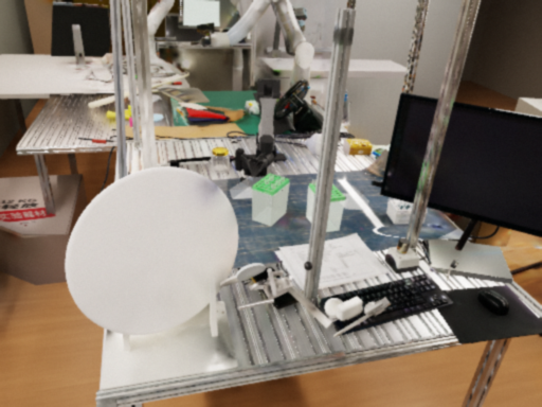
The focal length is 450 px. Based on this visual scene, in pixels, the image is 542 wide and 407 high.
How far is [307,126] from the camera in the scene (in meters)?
2.534

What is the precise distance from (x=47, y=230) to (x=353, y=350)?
5.771 feet

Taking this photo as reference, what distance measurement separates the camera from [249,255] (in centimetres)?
141.1

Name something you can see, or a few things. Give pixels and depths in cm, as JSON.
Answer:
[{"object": "mouse", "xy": [491, 303], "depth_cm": 123.9}, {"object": "white printed papers", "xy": [345, 263], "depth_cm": 139.8}, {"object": "pipette tip holder", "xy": [268, 213], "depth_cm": 154.6}, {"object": "stop switch box", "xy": [402, 257], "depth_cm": 136.8}]

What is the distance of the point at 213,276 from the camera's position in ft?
3.484

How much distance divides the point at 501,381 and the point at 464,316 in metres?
1.002

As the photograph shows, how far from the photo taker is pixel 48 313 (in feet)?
7.098

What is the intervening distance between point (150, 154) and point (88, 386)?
1222 millimetres

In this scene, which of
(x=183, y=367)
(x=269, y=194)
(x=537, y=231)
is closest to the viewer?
(x=183, y=367)

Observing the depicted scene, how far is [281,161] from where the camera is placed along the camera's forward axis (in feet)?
6.791

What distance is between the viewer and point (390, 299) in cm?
123.4

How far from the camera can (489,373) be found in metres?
1.378

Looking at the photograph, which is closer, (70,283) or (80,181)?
(70,283)

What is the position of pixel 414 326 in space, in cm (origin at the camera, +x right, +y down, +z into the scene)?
(37.8, 32.5, 118.0)

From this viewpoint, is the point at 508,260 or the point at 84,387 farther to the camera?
the point at 508,260

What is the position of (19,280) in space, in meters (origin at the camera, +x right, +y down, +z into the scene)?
(-1.325, 0.404, 2.359)

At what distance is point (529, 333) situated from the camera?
46.43 inches

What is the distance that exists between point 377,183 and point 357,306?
25.96 inches
